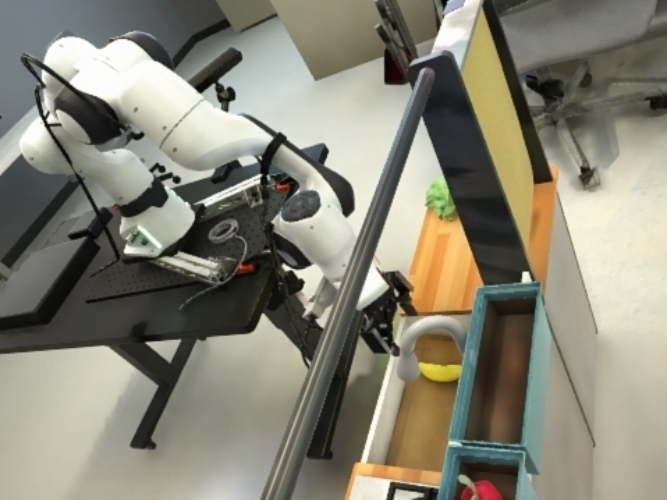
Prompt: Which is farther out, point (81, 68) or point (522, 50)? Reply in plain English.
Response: Point (522, 50) is the more distant one.

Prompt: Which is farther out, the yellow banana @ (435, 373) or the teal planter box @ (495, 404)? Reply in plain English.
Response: The yellow banana is the more distant one.

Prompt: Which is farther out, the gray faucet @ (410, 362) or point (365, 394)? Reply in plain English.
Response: Point (365, 394) is the more distant one.

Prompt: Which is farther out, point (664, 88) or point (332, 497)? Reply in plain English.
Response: Point (664, 88) is the more distant one.

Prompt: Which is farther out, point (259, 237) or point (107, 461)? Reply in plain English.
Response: Point (107, 461) is the more distant one.

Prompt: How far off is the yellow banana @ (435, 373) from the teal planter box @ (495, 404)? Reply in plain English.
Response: About 0.3 metres apart.

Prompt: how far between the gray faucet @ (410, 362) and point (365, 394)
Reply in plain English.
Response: It's about 1.0 metres.

